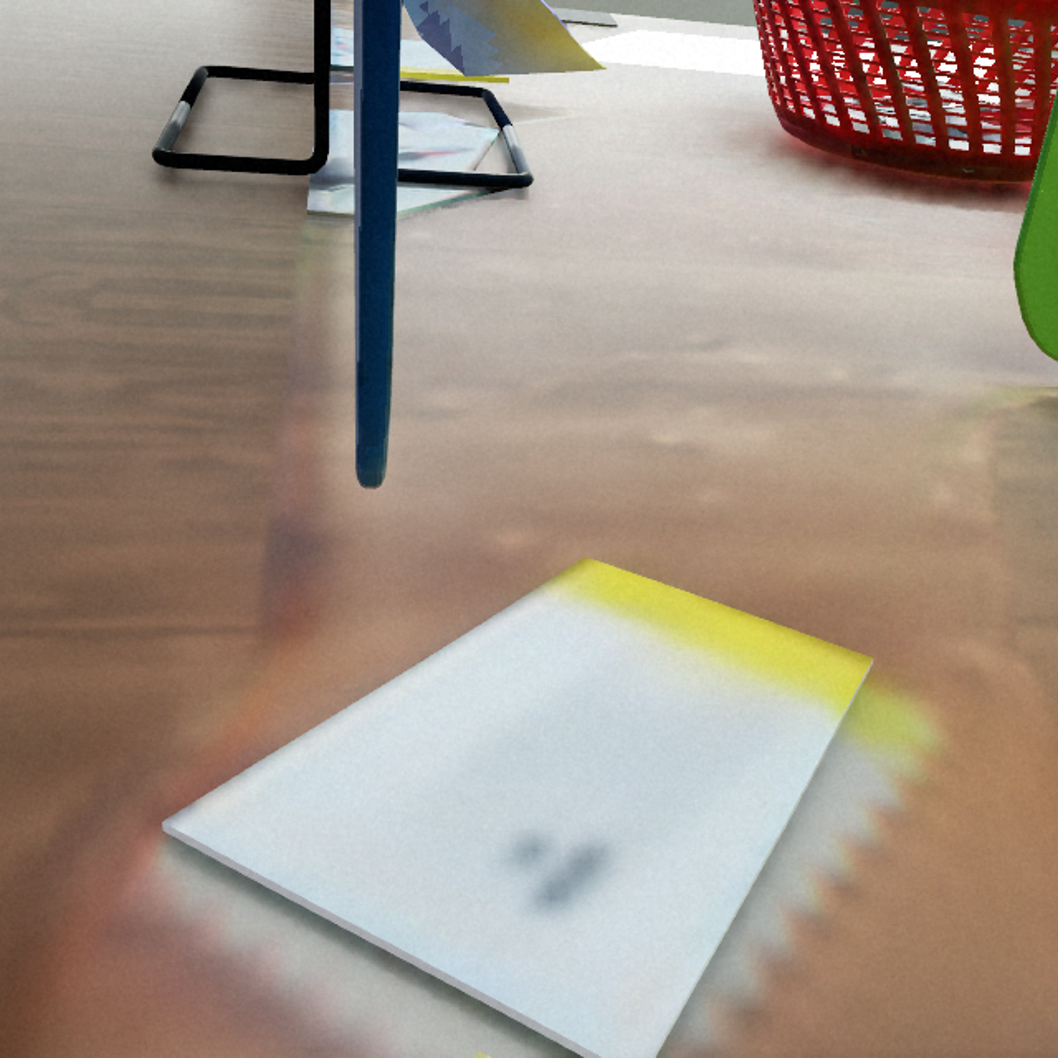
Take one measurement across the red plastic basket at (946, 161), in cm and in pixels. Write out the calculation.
Real size ≈ 10.1 cm
Edge pixels: (769, 91), (1050, 91)
Apparent size = 1050 - 769 = 281 px
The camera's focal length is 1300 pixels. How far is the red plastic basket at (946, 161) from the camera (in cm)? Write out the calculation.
Depth = focal length × real size / apparent size = 1300 × 10.1 / 281 = 46.7 cm
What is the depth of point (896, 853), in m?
0.143
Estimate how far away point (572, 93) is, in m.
0.521
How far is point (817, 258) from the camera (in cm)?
34.9
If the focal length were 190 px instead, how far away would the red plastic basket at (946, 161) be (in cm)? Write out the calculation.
Depth = focal length × real size / apparent size = 190 × 10.1 / 281 = 6.8 cm
